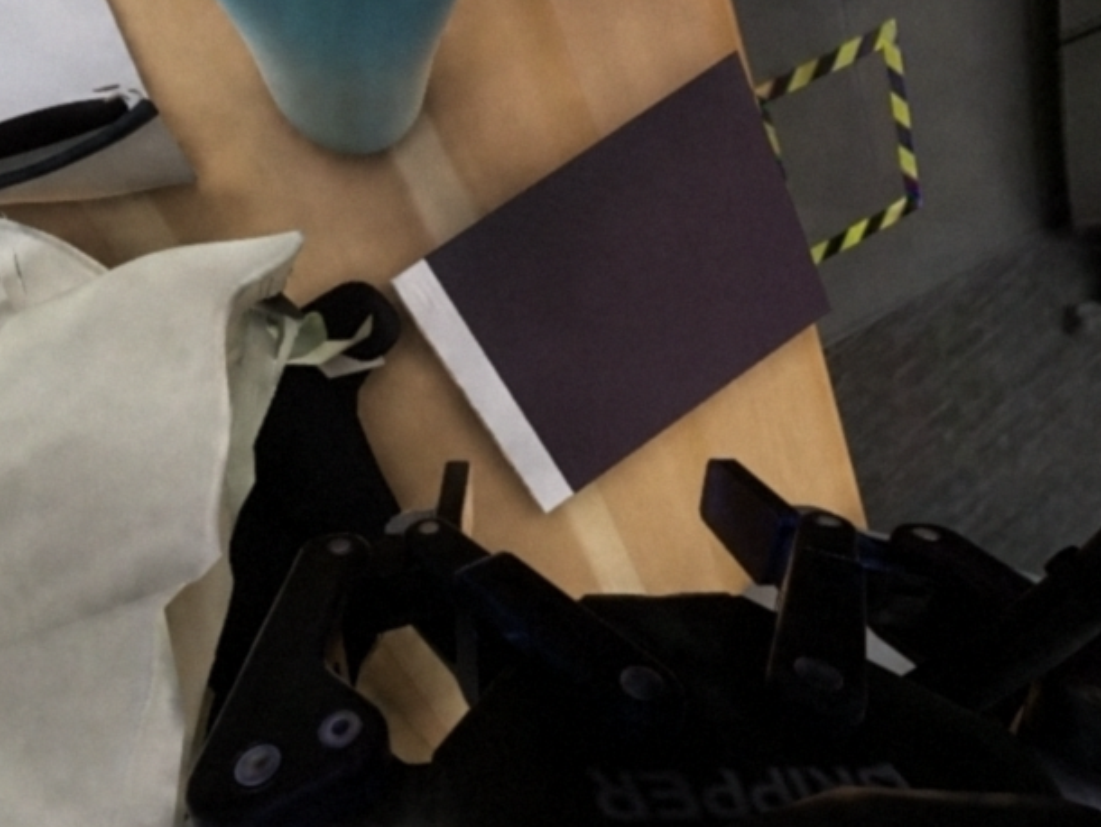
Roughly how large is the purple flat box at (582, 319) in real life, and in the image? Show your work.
Actual span ≈ 21.0 cm
Edge pixels: (465, 398), (786, 184)
Apparent span = sqrt((786 - 465)^2 + (398 - 184)^2) = 386 px
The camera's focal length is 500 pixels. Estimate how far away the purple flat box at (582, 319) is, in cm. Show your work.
Distance = focal length * actual span / apparent span = 500 * 21.0 / 386 = 27.2 cm
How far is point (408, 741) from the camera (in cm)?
27.1
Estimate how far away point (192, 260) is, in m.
0.115
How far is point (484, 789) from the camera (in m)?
0.062
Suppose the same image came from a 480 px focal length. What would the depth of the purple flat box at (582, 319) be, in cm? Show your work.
Distance = focal length * actual span / apparent span = 480 * 21.0 / 386 = 26.1 cm
